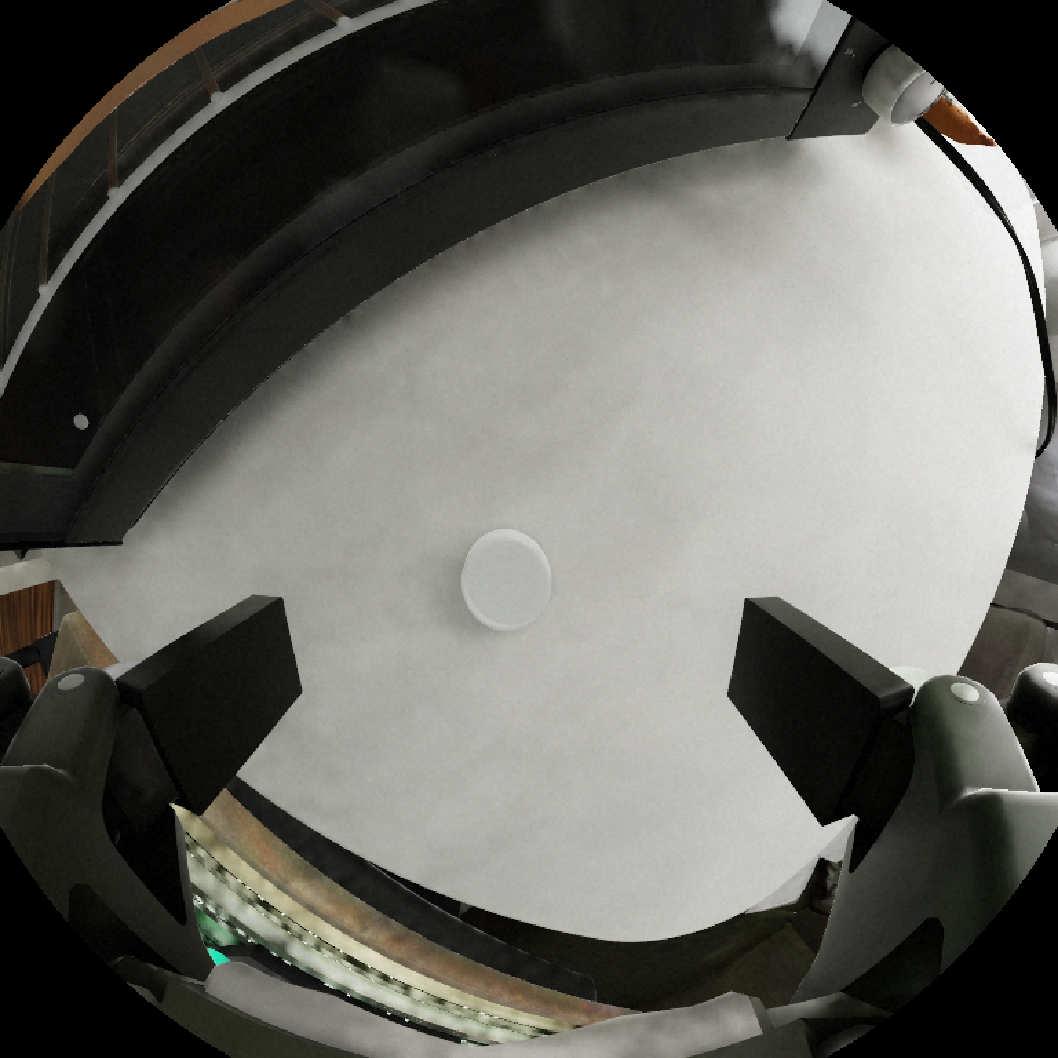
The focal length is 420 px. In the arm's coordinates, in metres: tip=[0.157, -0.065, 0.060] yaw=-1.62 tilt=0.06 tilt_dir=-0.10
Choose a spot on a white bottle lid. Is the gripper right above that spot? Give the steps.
White bottle lid: at (511, 583)
Spot straight below the gripper: (518, 589)
Offset right in the picture ≈ -0.002 m
Offset up in the picture ≈ 0.002 m
Picture right, in the arm's axes = (cos(yaw), sin(yaw)) = (cos(-1.62), sin(-1.62)) = (-0.049, -0.999)
Picture up, in the arm's axes = (-sin(yaw), cos(yaw)) = (0.999, -0.049)
Move = offset right × picture right + offset up × picture up = -0.002 × (-0.049, -0.999) + 0.002 × (0.999, -0.049) = (0.002, 0.002) m
Target = tip + move = (0.157, -0.065) + (0.002, 0.002) = (0.159, -0.063) m
Length of the move = √(0.002² + 0.002²) = 0.003 m
Lined up (within 0.02 m)? 0.003 < 0.02, so yes
